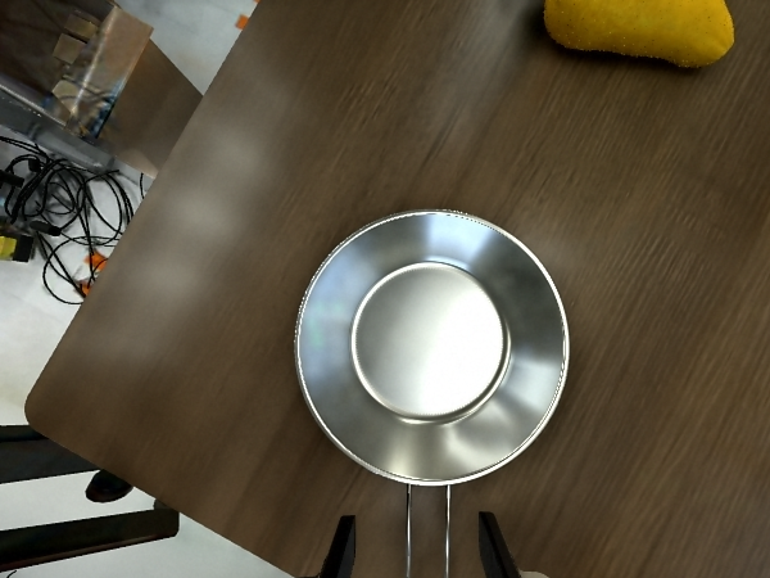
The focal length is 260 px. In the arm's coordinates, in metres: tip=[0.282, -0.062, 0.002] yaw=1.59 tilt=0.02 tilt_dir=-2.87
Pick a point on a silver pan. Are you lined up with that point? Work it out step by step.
Silver pan: at (447, 294)
Where the gripper would land: (416, 501)
Gap right in the picture ≈ 0.019 m
Gap up in the picture ≈ 0.120 m
Picture right, in the arm's axes = (cos(yaw), sin(yaw)) = (cos(1.59), sin(1.59)) = (-0.019, 1.000)
Picture up, in the arm's axes = (-sin(yaw), cos(yaw)) = (-1.000, -0.019)
Move = gap right × picture right + gap up × picture up = 0.019 × (-0.019, 1.000) + 0.120 × (-1.000, -0.019) = (-0.120, 0.017) m
Target = tip + move = (0.282, -0.062) + (-0.120, 0.017) = (0.162, -0.045) m
Distance to move = √((-0.120)² + 0.017²) = 0.121 m
Lined up (within 0.02 m)? 0.121 ≥ 0.02, so no
